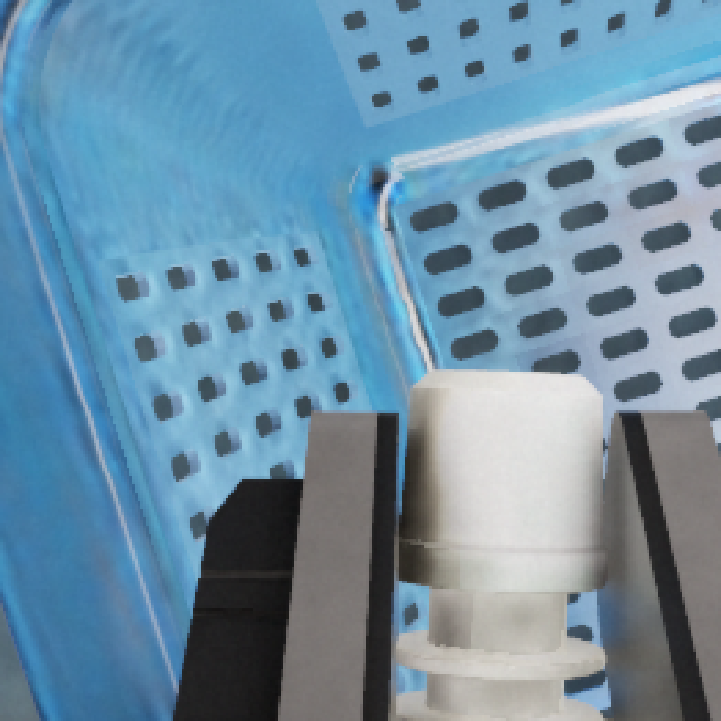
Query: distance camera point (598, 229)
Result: Around 10.3 in
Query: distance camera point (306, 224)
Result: Around 10.0 in
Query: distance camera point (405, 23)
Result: Around 8.7 in
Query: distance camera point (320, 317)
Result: Around 9.7 in
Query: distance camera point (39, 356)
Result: Around 6.8 in
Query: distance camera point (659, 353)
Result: Around 10.3 in
